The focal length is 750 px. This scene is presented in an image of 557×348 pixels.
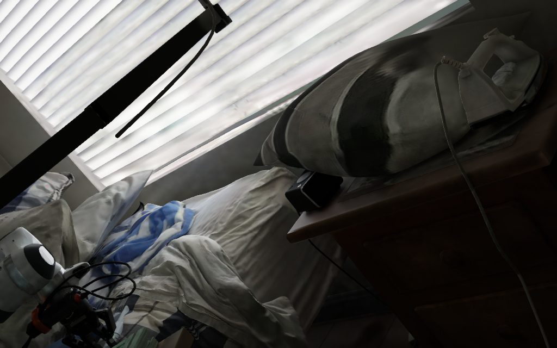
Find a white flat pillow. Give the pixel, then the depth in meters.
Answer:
[118,201], 2.301 meters

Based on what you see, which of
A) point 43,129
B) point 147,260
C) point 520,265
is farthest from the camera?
point 43,129

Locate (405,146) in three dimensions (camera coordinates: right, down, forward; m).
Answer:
(0.251, -0.054, 1.476)

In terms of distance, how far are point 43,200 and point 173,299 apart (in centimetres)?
80.1

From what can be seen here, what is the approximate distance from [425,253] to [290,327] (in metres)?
0.403

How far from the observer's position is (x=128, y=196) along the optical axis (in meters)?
2.326

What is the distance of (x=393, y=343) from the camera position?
2266 millimetres

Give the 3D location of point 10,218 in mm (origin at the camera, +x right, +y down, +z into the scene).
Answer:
(-758, 127, 2108)

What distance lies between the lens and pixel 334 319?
8.700ft

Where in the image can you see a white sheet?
(195, 258)

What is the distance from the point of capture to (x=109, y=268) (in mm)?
2148

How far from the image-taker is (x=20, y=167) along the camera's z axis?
0.769 m

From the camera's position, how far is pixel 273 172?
2.081 meters

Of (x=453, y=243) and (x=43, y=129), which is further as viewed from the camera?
(x=43, y=129)

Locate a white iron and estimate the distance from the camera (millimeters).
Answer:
(516, 92), 1332 millimeters

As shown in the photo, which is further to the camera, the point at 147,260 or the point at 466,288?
the point at 147,260

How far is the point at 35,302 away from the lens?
1.989 metres

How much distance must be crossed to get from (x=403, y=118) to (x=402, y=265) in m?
0.346

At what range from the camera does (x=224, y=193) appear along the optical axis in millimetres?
2152

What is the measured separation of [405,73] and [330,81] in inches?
7.90
